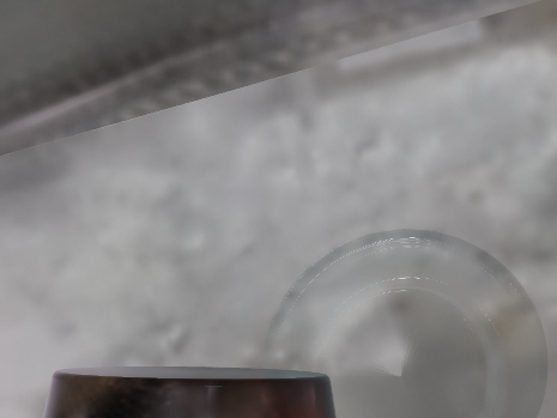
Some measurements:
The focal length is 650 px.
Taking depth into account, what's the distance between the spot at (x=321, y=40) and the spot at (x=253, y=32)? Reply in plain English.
It's about 24 millimetres.
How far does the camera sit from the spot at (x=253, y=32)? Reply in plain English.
The spot at (x=253, y=32) sits about 224 millimetres away.
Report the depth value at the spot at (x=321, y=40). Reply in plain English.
That's 229 millimetres.
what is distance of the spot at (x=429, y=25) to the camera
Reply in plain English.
Close to 232 millimetres.
